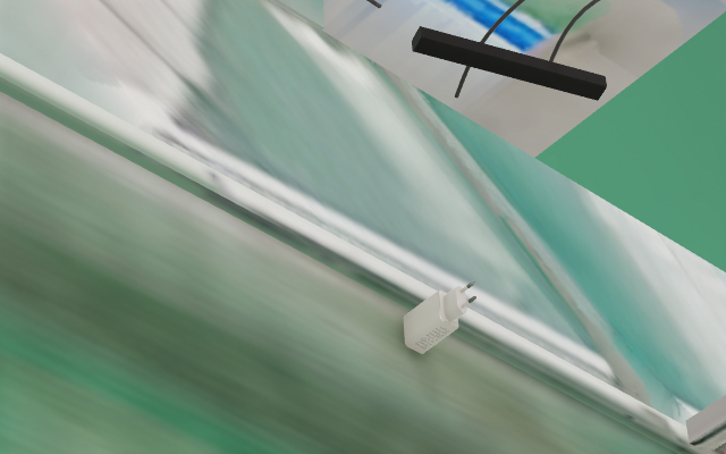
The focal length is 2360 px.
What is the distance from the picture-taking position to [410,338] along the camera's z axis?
228.3cm

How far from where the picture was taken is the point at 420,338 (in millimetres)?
2278

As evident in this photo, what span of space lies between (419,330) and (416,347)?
2.1cm

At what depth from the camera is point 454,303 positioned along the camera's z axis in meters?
2.260

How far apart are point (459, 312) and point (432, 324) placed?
30 millimetres

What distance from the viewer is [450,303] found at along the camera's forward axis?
2.265 meters

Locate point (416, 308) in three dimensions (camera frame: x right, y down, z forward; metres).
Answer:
(0.052, 0.079, 2.296)

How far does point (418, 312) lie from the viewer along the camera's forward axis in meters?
2.291

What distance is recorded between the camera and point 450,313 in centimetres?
226.1

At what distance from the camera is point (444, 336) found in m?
2.277

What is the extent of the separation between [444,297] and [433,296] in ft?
0.035

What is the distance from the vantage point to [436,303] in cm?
227.4

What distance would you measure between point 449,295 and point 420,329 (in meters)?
0.044

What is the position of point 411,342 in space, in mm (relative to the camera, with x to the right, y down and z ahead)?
(47, 112, 2283)

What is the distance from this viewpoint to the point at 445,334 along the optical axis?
89.53 inches

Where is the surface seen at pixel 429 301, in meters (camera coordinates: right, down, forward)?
(0.064, 0.072, 2.285)
